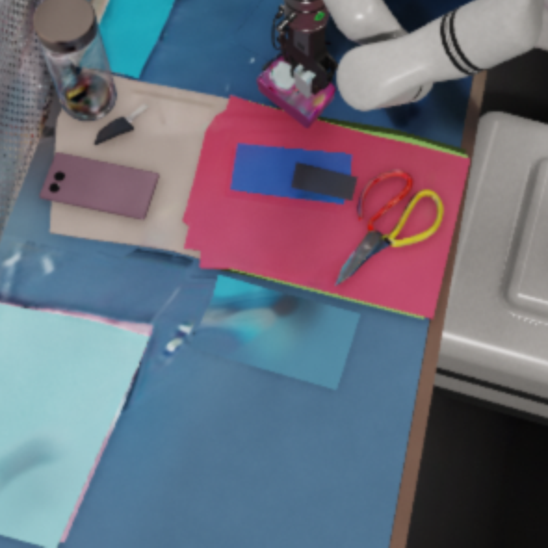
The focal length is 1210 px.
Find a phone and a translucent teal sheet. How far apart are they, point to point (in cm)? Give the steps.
Phone: pixel (110, 182), depth ≈ 164.4 cm
Translucent teal sheet: pixel (259, 320), depth ≈ 157.9 cm
Difference in the image plane ≈ 27.5 cm
Depth difference = 164.4 − 157.9 = 6.5 cm
Distance = √(difference in the image plane² + depth difference²) = √(27.5² + 6.5²) = 28.3 cm
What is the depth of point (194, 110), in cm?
171.8
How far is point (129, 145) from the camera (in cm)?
168.4
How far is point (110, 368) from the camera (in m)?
1.525
